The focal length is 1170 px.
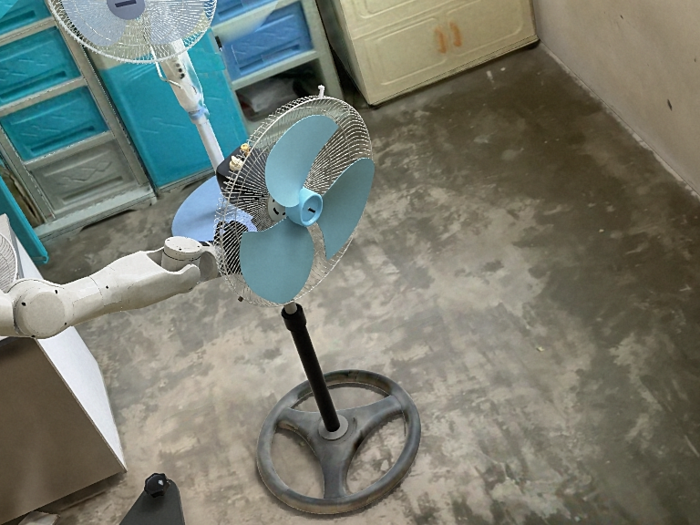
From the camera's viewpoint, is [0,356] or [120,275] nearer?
[120,275]

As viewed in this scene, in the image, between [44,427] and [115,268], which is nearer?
[115,268]

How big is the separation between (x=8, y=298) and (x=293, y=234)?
571 mm

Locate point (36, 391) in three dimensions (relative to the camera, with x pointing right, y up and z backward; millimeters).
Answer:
(-751, -309, -2792)

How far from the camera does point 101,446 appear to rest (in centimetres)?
299.0

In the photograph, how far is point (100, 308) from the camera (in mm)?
2234

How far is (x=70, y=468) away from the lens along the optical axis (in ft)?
9.85

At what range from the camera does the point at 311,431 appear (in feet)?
9.89

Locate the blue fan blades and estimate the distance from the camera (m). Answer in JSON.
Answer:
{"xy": [283, 255], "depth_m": 2.355}

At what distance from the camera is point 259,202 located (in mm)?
2344

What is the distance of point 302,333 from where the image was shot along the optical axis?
2699mm

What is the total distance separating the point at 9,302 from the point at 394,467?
3.784ft

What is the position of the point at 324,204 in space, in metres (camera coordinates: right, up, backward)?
(-0.054, 0.120, -2.413)

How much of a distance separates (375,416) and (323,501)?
0.27 metres

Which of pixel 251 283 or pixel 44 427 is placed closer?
pixel 251 283

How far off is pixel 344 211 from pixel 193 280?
1.186ft

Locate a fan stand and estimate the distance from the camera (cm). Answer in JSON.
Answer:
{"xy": [336, 430], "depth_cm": 298.1}

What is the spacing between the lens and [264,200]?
92.09 inches

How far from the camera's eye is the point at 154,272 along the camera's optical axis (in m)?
2.28
